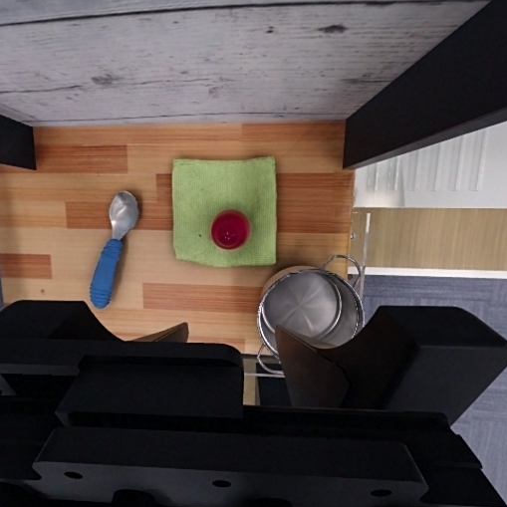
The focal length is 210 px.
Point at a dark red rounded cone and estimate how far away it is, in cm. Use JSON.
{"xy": [229, 222], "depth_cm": 17.6}
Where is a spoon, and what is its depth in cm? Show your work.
Position in the image: (126, 213)
Edge pixels: (100, 308), (128, 192)
Size in the image = sqrt((128 - 100)^2 + (308 - 192)^2) = 119 px
Real size ≈ 13.2 cm
Distance from the camera = focal length * real size / size in the image = 210 * 13.2 / 119 = 23.3 cm
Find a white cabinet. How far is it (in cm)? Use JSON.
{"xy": [400, 272], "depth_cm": 32.8}
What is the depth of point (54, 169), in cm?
22.8
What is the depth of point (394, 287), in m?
0.80
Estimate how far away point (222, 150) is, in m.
0.21
